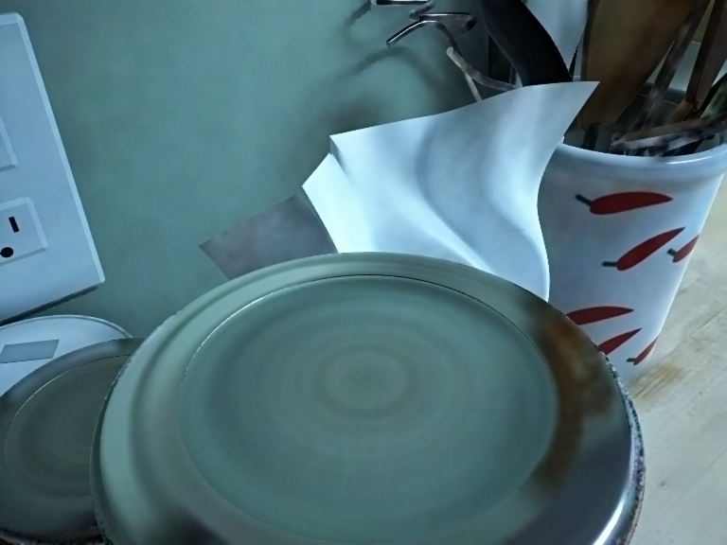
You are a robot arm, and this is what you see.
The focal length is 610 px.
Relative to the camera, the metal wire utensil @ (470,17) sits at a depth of 28.6 centimetres.
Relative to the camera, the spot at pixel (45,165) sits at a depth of 24.7 centimetres.
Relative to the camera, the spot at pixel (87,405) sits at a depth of 15.6 centimetres.
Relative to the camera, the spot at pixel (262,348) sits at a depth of 8.0 centimetres.
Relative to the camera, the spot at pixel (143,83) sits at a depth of 26.2 centimetres.
